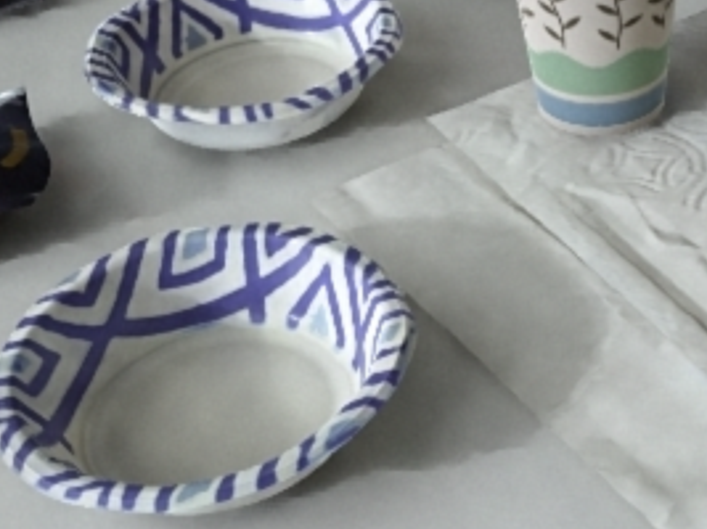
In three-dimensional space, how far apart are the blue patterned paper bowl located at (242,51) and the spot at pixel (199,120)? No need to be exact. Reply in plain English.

The estimated distance from the spot at pixel (199,120) to the blue patterned paper bowl located at (242,51) is 12cm.

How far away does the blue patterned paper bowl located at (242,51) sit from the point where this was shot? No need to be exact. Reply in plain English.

From the viewpoint of this photo, the blue patterned paper bowl located at (242,51) is 72cm away.

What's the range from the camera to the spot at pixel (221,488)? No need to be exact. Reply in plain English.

The camera's distance to the spot at pixel (221,488) comes out to 42cm.

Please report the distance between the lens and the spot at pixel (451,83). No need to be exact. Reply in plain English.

The spot at pixel (451,83) has a depth from the camera of 67cm.

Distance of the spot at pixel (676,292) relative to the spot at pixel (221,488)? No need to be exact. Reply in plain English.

The distance separating the spot at pixel (221,488) and the spot at pixel (676,292) is roughly 20cm.

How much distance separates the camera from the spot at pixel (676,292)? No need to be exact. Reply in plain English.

The z-distance from the camera to the spot at pixel (676,292) is 51cm.

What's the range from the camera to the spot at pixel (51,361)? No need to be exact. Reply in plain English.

Seen from the camera, the spot at pixel (51,361) lies at a depth of 50cm.

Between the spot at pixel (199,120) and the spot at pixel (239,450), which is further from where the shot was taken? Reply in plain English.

From the camera's viewpoint, the farther of the spot at pixel (239,450) and the spot at pixel (199,120) is the spot at pixel (199,120).

